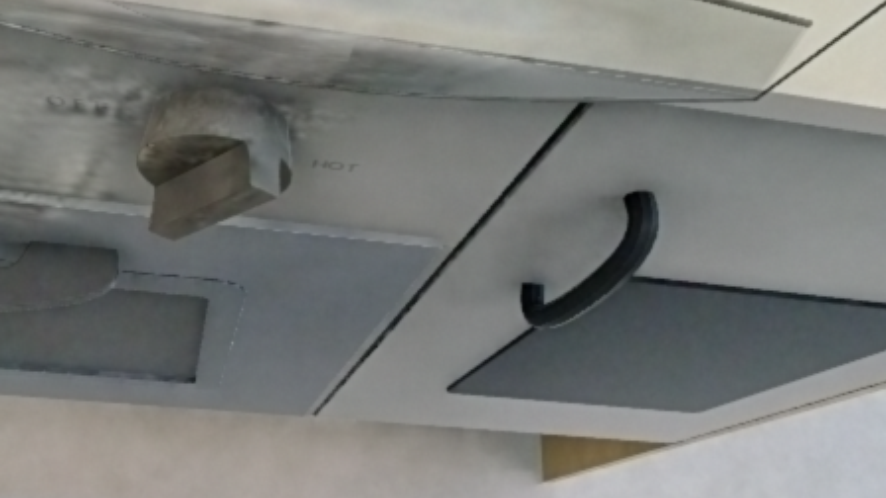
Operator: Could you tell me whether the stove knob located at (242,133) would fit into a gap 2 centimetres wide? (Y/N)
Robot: N.
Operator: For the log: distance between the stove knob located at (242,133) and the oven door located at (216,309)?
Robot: Roughly 16.7 centimetres.
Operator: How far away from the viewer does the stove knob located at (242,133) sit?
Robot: Roughly 20.5 centimetres.
